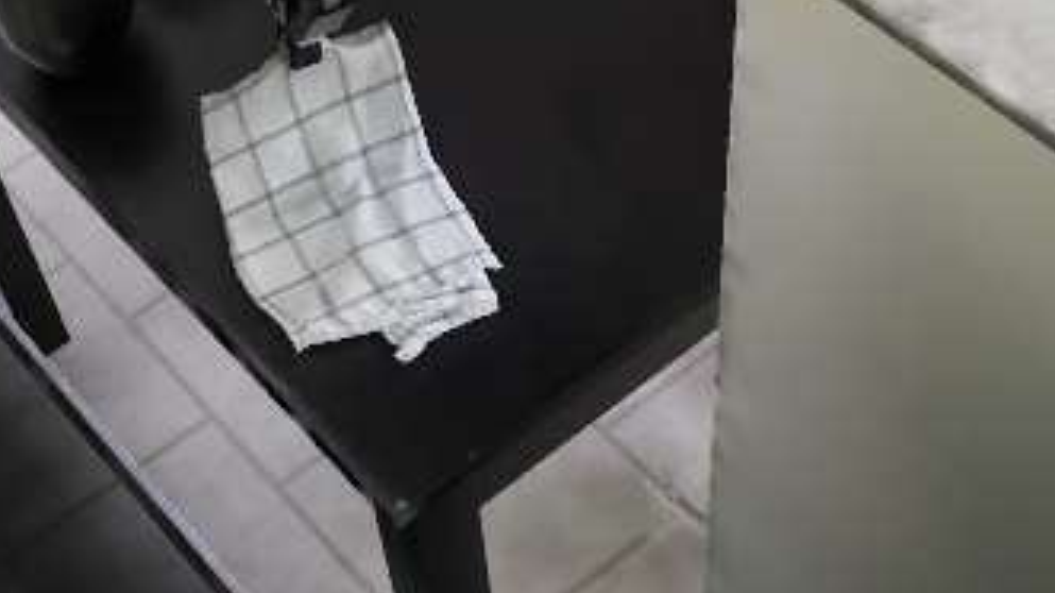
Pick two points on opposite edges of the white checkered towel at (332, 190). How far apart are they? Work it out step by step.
Physical span ≈ 20.9 cm
Edges: (270, 56), (410, 359)
Apparent span = sqrt((410 - 270)^2 + (359 - 56)^2) = 334 px
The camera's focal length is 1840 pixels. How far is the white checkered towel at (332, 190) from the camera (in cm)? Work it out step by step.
Distance from the camera = focal length * physical span / apparent span = 1840 * 20.9 / 334 = 115.1 cm
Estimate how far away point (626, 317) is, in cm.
114.1
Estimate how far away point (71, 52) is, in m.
1.29
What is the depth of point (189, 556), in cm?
192.3
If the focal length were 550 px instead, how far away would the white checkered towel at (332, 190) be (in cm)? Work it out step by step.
Distance from the camera = focal length * physical span / apparent span = 550 * 20.9 / 334 = 34.4 cm
